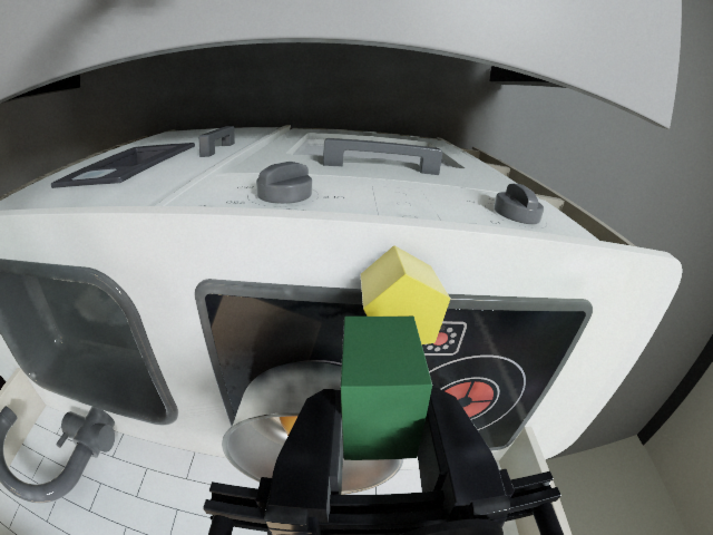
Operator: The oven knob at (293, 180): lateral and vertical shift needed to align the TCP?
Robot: 2.0 inches left; 2.4 inches up
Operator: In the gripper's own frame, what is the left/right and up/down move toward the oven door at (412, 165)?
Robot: 2.1 inches right; 2.4 inches up
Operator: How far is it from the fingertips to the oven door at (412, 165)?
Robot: 11.8 inches
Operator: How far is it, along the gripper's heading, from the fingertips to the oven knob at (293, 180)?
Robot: 5.5 inches
